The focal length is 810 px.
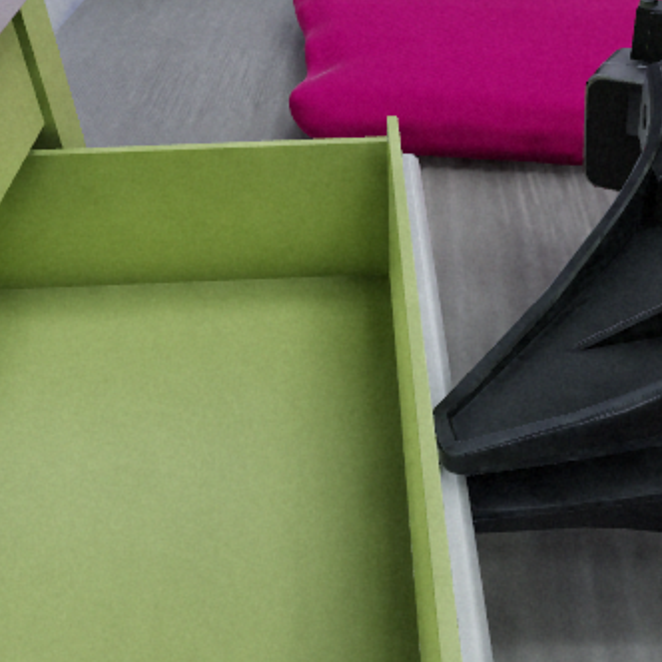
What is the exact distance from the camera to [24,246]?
0.248 metres

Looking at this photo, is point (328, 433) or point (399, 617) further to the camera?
point (328, 433)

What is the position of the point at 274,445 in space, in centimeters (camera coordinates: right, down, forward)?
(-1.4, 2.8, 20.7)

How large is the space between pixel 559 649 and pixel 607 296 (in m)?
0.092

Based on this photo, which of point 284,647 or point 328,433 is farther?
point 328,433

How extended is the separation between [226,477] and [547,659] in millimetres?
90

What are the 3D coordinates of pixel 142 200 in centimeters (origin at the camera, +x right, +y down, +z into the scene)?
(-5.4, -3.8, 23.6)

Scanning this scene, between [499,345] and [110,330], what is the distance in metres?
0.128

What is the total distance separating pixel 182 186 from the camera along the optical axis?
0.233m

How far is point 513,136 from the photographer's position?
351 mm

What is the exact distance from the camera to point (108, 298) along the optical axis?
0.833 feet

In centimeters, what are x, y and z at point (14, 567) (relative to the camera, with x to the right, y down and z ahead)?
(-6.9, 5.2, 18.7)

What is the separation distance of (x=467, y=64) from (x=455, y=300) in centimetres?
14.1

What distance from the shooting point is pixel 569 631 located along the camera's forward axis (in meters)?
0.204

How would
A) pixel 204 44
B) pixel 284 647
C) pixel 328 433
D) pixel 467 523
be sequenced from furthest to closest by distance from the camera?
pixel 204 44, pixel 328 433, pixel 284 647, pixel 467 523

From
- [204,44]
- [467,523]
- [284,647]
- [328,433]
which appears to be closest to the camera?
[467,523]

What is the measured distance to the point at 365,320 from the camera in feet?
0.786

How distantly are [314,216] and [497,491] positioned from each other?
0.111 meters

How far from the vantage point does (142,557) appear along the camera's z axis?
0.612ft

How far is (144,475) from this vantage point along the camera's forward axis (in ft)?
0.667

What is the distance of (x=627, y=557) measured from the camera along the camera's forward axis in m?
0.218

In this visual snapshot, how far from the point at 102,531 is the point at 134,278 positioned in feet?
0.294
